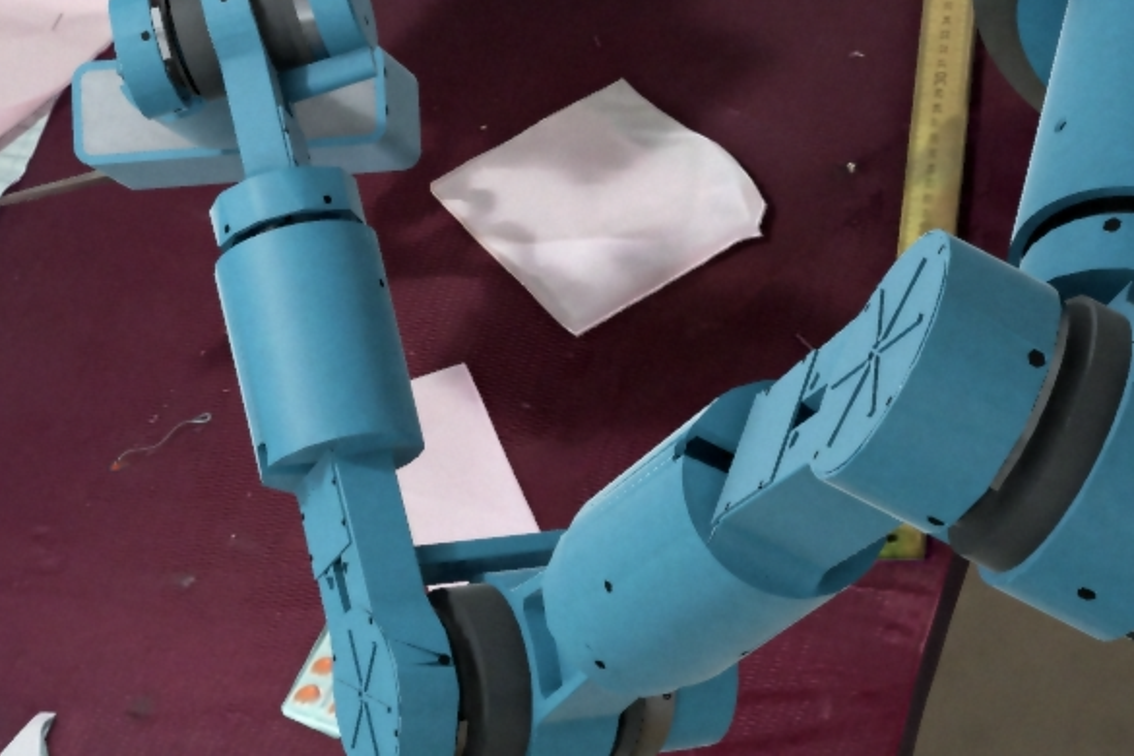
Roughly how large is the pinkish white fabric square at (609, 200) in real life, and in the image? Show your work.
Actual size ≈ 12.5 cm
Edges: (499, 261), (715, 142)
Size in the image = √((715 − 499)² + (261 − 142)²) = 247 px
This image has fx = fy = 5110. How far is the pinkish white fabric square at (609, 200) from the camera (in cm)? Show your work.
Distance = focal length × actual size / size in the image = 5110 × 12.5 / 247 = 258.6 cm
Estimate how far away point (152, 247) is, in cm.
257.1
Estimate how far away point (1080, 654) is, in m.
3.329
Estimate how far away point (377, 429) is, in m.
2.033
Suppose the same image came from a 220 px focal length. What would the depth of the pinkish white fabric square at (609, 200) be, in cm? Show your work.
Distance = focal length × actual size / size in the image = 220 × 12.5 / 247 = 11.1 cm
